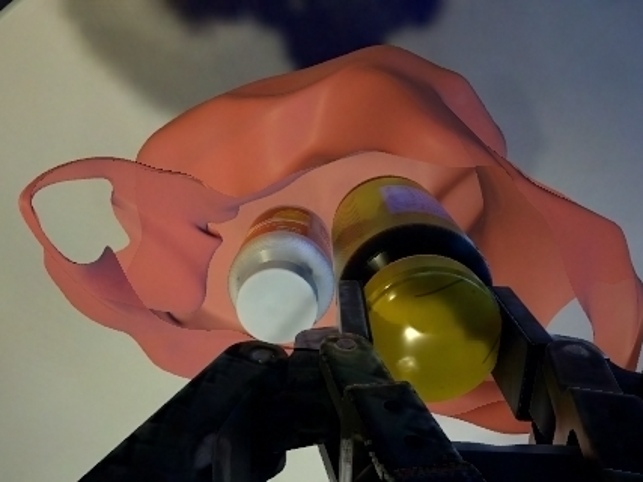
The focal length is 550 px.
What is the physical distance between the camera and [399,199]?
7.81 inches

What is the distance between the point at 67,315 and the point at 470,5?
321 millimetres

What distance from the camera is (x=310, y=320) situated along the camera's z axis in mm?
264

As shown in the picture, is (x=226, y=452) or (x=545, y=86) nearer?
(x=226, y=452)

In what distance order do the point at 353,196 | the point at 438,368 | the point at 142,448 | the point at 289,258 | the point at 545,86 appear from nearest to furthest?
the point at 142,448 → the point at 438,368 → the point at 353,196 → the point at 289,258 → the point at 545,86

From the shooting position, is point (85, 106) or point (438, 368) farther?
point (85, 106)

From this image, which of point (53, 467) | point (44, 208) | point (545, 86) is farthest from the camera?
point (53, 467)

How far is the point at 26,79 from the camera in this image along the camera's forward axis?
0.326 m

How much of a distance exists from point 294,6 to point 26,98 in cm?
17.0

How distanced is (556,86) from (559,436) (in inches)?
10.66

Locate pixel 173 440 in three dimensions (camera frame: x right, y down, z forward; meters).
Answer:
(-0.024, 0.032, 0.088)

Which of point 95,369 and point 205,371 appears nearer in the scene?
point 205,371

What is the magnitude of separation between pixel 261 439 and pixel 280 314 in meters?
0.149

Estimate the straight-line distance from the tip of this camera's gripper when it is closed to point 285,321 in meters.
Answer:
0.108

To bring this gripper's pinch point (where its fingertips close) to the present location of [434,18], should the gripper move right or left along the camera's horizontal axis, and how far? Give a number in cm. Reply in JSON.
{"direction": "right", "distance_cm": 3.4}

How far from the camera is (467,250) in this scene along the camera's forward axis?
168 millimetres

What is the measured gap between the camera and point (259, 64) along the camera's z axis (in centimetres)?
32.3

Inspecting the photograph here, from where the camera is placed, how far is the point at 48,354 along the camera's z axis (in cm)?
38.3

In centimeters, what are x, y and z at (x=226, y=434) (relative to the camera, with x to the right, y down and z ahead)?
(-1.7, 3.4, 9.6)

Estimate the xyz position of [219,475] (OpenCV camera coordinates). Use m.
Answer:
(-0.018, 0.040, 0.095)

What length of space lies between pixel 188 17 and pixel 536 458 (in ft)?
0.980

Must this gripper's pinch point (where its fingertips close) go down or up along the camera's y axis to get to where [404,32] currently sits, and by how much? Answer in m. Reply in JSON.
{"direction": "up", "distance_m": 0.141}

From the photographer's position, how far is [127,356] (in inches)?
15.05

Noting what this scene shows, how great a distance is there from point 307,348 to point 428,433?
4.7cm

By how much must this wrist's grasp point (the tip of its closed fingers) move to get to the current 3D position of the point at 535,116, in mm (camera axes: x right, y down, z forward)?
(97, -95, 163)

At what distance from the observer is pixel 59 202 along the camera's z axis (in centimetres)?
34.9

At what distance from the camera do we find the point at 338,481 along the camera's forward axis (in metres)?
0.110
